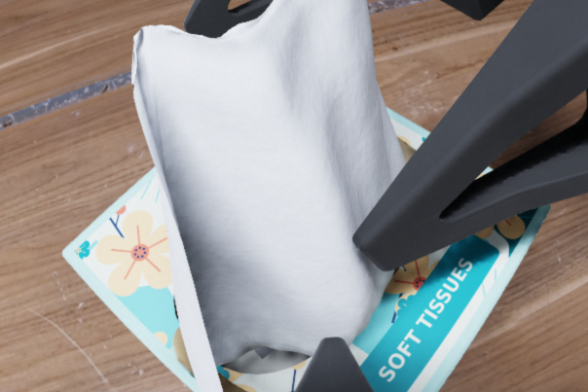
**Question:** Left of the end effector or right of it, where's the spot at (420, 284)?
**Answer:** right

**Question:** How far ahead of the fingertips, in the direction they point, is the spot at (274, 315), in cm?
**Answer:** 0.5 cm

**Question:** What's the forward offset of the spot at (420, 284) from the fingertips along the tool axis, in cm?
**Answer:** 3.2 cm

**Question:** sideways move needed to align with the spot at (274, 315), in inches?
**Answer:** left: 0.5 in

